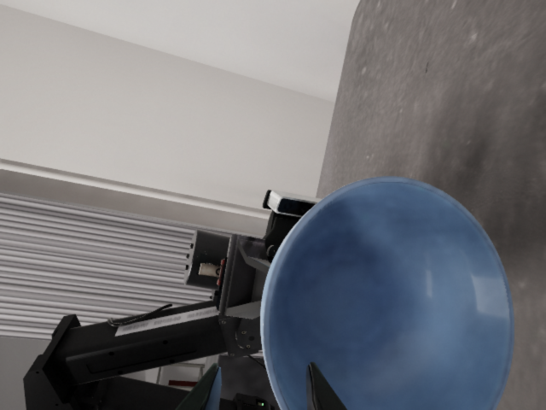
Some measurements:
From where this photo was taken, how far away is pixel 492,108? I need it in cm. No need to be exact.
34 cm
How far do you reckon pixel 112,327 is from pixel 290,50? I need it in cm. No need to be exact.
99 cm
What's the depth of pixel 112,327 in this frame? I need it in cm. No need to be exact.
39 cm
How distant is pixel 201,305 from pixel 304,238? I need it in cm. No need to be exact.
27 cm
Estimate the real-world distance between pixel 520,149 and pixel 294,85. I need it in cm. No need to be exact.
120 cm
